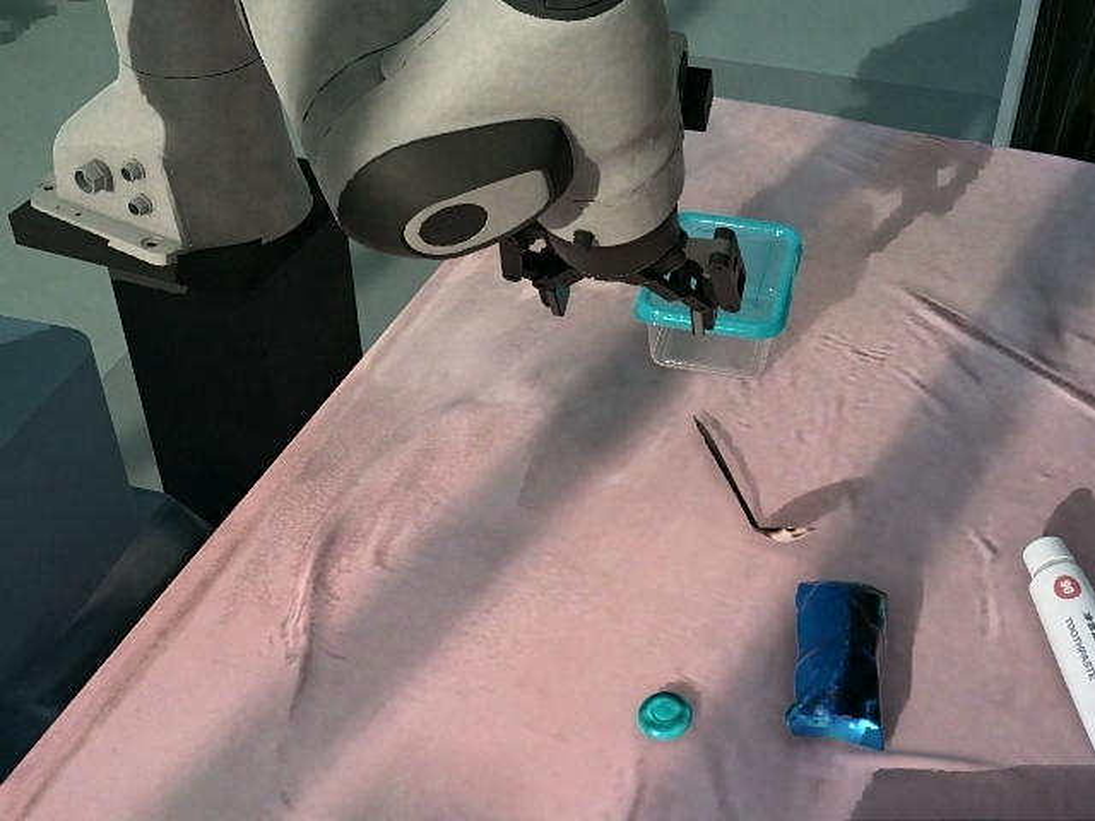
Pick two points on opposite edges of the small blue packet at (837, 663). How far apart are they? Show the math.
Actual size ≈ 5.0 cm
Edges: (795, 662), (882, 666)
Size in pixels = √((882 − 795)² + (666 − 662)²) = 87 px
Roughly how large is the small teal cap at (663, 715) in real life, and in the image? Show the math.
Actual size ≈ 3.0 cm
Edges: (638, 715), (692, 715)
Size in pixels = 692 − 638 = 54 px
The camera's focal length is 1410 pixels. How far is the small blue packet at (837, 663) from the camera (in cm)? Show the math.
Distance from the camera = focal length × actual size / size in pixels = 1410 × 5.0 / 87 = 81.0 cm
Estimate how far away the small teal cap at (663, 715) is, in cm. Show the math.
Distance from the camera = focal length × actual size / size in pixels = 1410 × 3.0 / 54 = 78.3 cm
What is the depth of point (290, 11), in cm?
64.7
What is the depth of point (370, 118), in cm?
61.3
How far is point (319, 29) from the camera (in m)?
0.636
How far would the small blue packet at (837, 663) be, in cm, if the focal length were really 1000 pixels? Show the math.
Distance from the camera = focal length × actual size / size in pixels = 1000 × 5.0 / 87 = 57.5 cm
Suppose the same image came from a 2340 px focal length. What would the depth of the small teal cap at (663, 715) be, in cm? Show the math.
Distance from the camera = focal length × actual size / size in pixels = 2340 × 3.0 / 54 = 130.0 cm
